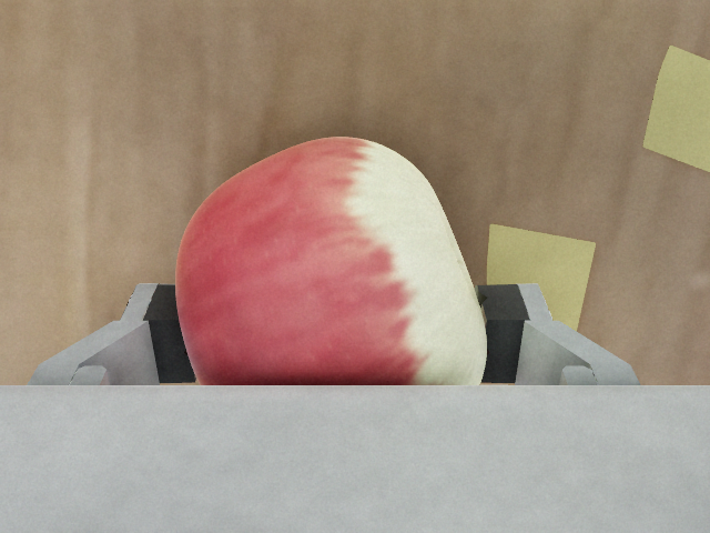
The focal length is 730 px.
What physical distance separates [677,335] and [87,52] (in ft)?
0.625

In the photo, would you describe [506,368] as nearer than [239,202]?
No

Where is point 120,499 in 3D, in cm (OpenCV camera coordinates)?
(-3.4, 3.3, 10.5)

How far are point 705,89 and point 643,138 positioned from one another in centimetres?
2.0

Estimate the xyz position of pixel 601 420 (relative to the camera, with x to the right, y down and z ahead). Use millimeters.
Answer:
(40, 25, 118)

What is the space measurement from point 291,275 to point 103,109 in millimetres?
102

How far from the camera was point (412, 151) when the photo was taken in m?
0.206

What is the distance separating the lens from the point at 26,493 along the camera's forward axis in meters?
0.106

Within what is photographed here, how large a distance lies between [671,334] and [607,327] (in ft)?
0.066

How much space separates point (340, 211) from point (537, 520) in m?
0.063

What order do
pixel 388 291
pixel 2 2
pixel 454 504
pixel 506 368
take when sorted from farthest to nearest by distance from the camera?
pixel 2 2
pixel 506 368
pixel 388 291
pixel 454 504

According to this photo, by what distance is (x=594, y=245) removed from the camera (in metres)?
0.214

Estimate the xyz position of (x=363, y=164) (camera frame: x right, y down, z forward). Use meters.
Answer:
(0.002, -0.020, 0.143)

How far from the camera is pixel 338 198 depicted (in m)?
0.136

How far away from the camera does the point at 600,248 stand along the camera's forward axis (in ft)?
0.704

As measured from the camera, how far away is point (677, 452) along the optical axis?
112 millimetres

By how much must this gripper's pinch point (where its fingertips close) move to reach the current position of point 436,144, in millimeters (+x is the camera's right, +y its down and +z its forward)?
(27, -44, 27)

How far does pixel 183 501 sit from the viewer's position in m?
0.104

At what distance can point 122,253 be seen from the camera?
0.216 m

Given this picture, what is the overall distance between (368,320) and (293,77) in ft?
0.312

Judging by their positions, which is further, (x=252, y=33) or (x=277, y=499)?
(x=252, y=33)

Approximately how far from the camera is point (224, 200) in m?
0.147

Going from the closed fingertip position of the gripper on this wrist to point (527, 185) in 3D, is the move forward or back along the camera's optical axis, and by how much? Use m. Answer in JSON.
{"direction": "forward", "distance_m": 0.031}

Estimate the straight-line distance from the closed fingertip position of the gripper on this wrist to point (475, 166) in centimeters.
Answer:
6.1

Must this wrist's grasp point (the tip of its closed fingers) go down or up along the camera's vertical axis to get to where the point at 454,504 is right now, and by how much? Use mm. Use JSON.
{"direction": "down", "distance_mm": 25}

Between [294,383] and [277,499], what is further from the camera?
[294,383]

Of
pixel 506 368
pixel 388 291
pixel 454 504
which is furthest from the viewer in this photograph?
pixel 506 368
